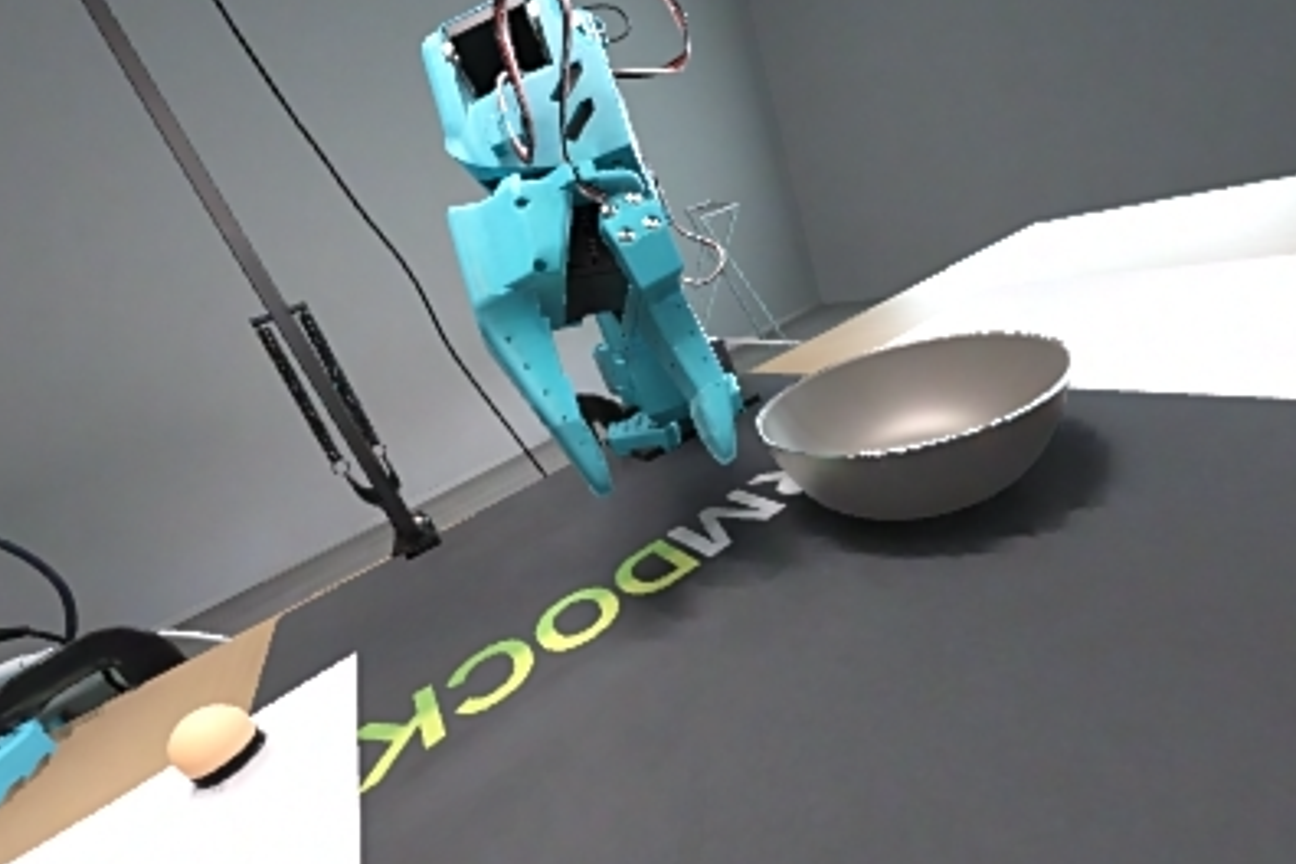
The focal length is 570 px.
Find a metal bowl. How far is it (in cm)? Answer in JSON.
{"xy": [898, 466], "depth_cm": 18.8}
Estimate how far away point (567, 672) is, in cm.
21.0
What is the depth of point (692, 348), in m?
0.197
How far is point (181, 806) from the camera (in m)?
0.216
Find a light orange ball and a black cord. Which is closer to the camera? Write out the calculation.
Light orange ball: at (191, 751), depth ≈ 21.2 cm
Black cord: at (70, 623), depth ≈ 37.3 cm
Depths: 21.2 < 37.3
Closer: light orange ball
